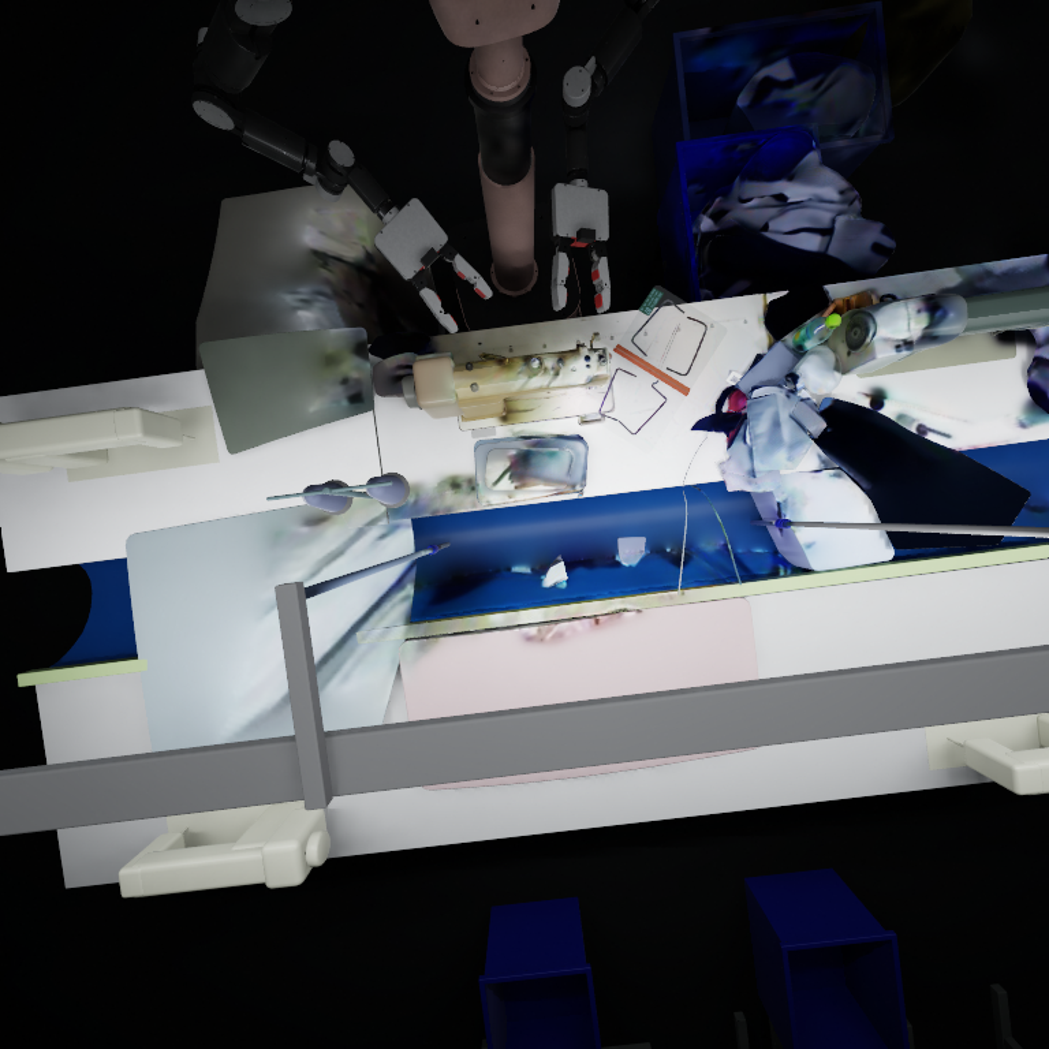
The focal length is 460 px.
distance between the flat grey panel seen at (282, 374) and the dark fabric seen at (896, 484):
183 centimetres
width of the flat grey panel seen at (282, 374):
30 centimetres
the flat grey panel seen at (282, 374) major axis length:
49 centimetres
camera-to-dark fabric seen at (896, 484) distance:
132 centimetres
